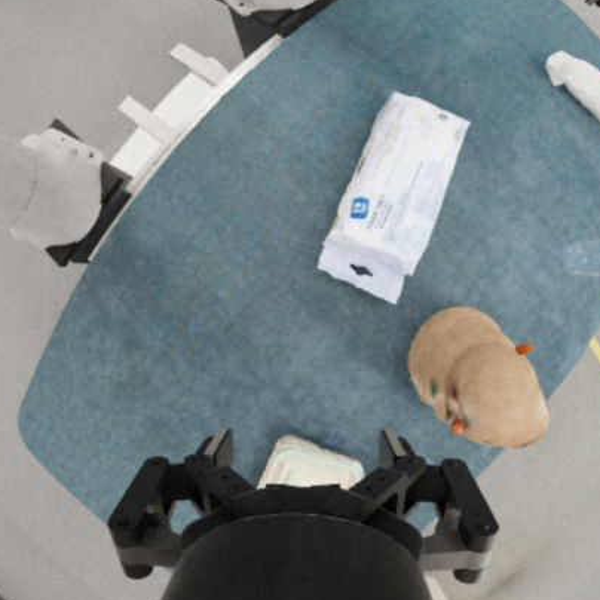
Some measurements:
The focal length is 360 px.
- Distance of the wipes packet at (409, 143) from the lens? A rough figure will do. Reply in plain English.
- About 14 inches.
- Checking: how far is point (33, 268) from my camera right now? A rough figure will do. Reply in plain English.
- Its depth is about 49 inches.
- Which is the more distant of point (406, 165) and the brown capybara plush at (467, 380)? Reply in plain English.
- Point (406, 165) is further.
